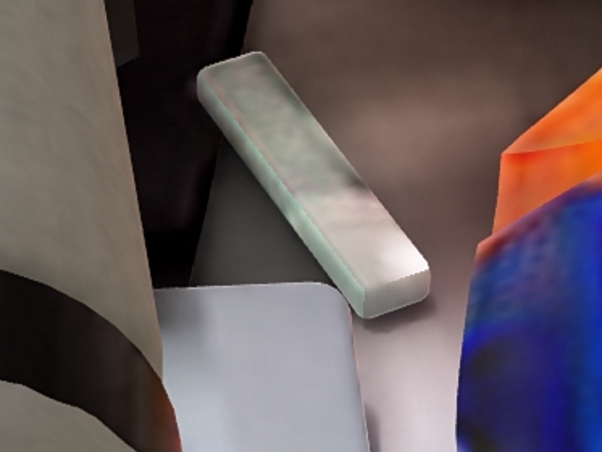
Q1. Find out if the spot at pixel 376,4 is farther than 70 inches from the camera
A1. no

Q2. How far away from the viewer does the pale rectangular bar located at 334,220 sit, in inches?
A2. ~31.3 inches

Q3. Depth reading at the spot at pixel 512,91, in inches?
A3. ~33.2 inches

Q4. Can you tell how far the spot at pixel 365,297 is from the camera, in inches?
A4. ~30.7 inches

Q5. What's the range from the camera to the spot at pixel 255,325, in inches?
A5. ~29.4 inches

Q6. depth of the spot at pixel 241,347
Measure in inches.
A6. ~29.2 inches

